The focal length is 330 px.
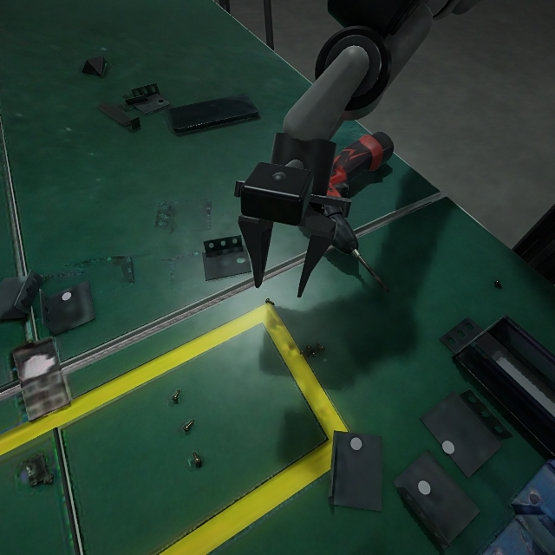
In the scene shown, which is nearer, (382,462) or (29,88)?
(382,462)

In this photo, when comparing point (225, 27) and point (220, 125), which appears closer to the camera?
point (220, 125)

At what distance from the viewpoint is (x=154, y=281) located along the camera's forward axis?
0.441 metres

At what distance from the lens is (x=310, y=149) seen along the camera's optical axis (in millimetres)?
273

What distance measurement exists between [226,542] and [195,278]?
284 millimetres

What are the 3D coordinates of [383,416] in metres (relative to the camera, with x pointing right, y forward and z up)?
(0.112, 0.350, -0.147)

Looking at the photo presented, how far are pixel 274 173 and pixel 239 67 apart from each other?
2.192ft

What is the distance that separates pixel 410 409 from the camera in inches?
13.90

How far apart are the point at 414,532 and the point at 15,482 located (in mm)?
377

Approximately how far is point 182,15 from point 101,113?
47.6cm

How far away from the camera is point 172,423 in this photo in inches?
13.75

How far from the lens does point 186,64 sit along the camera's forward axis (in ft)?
2.491

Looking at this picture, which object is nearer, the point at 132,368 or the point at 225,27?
the point at 132,368

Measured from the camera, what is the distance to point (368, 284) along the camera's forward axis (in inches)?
17.26

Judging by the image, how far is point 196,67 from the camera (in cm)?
75.2

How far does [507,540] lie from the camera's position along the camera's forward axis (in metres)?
0.291

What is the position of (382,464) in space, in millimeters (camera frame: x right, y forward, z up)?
(104, 326, -184)
